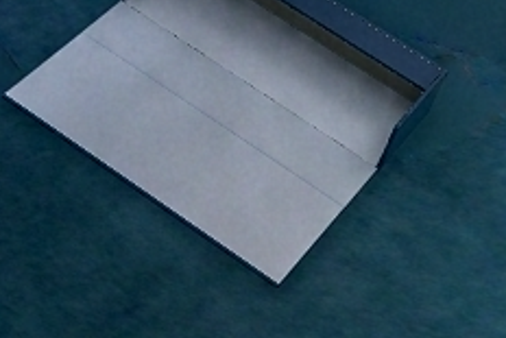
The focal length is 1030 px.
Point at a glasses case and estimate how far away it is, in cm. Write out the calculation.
Position in the image: (175, 79)
Edge pixels: (113, 6), (367, 183)
Size in the image = sqrt((367 - 113)^2 + (183 - 6)^2) = 310 px
True size ≈ 15.2 cm
Distance from the camera = focal length * true size / size in the image = 1030 * 15.2 / 310 = 50.5 cm
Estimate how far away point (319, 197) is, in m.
0.46
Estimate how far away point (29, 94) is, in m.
0.46
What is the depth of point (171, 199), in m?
0.45
